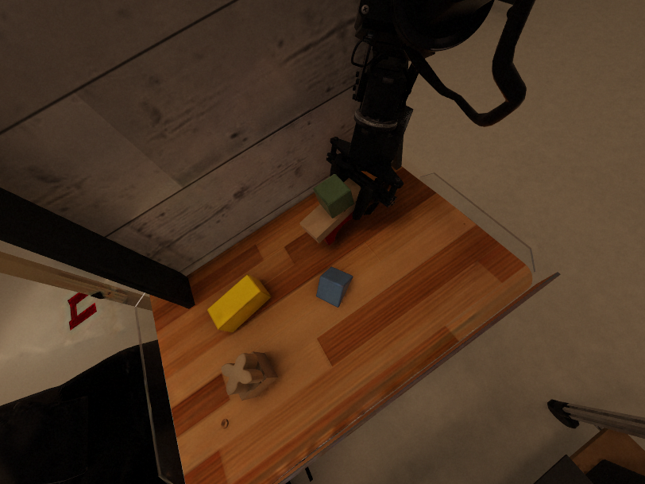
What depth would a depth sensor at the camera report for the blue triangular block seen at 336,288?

279 mm.

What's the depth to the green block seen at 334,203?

253 mm.

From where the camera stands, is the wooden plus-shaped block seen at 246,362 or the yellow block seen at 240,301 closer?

The wooden plus-shaped block.

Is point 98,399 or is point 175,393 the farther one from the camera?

Point 98,399.

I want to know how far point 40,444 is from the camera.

278 mm.

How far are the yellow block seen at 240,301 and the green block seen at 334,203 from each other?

149 mm.

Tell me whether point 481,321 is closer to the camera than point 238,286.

Yes.

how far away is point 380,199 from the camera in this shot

257 mm.

